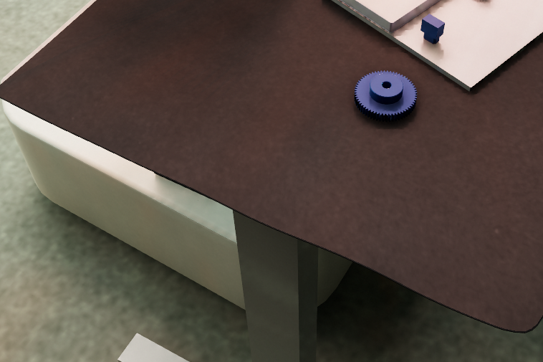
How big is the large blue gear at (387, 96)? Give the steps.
Physical span ≈ 6.3 cm
Endpoints: (353, 96), (416, 96)
Span in the image = 416 − 353 = 63 px
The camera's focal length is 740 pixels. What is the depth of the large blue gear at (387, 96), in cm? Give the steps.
Depth = focal length × physical span / span in the image = 740 × 6.3 / 63 = 74.0 cm
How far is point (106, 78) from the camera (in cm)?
77.6
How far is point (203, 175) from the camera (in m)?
0.69
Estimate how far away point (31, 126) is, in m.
1.48
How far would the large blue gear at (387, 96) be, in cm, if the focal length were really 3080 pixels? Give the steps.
Depth = focal length × physical span / span in the image = 3080 × 6.3 / 63 = 308.0 cm
